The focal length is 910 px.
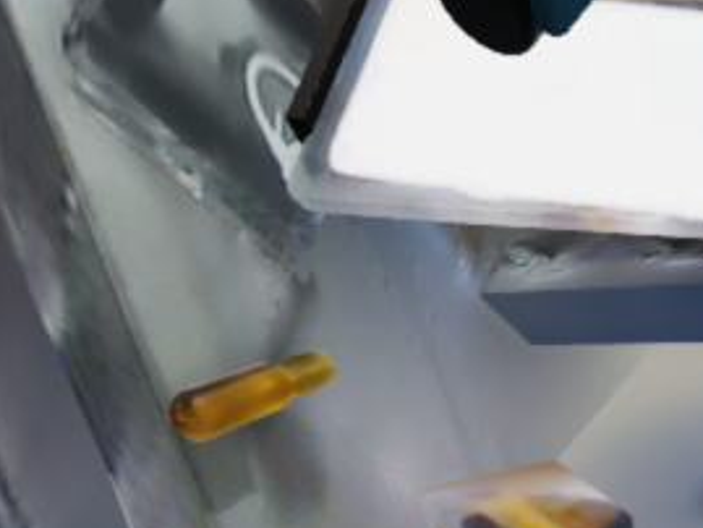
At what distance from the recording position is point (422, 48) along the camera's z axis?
0.28 metres

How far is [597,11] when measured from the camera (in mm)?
264

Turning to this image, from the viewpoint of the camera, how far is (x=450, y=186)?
0.25 metres

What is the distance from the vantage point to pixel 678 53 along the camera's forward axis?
25.0 centimetres

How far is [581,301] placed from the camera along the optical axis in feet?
1.20
